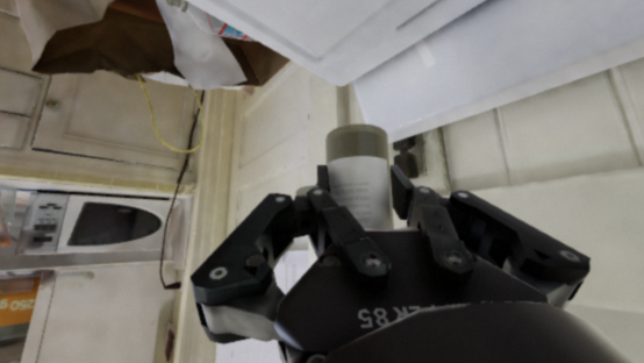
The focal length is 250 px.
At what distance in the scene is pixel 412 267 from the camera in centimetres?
8.4

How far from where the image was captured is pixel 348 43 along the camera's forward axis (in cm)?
23.6

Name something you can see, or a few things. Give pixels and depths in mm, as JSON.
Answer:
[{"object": "microwave", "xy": [142, 226], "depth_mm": 1214}, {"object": "food package", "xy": [11, 303], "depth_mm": 1071}]

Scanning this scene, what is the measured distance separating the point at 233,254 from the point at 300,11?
20.0cm

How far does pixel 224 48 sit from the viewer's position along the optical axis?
16.95 inches

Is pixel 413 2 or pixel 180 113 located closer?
pixel 413 2

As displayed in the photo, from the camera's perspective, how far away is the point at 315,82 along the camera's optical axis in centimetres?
50.9

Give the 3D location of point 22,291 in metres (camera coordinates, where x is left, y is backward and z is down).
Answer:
(1.200, -1.076, 0.443)

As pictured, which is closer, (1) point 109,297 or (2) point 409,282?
(2) point 409,282

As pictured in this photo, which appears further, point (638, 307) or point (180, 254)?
point (180, 254)

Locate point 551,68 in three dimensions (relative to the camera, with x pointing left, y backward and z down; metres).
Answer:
(-0.181, -0.181, -0.089)

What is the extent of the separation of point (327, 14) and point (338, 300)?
218mm

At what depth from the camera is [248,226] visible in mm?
100

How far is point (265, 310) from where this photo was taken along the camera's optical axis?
0.074 meters

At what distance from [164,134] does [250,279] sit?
1384mm

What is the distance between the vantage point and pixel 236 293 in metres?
0.077

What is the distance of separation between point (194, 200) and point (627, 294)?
1.336m

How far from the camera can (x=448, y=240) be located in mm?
83
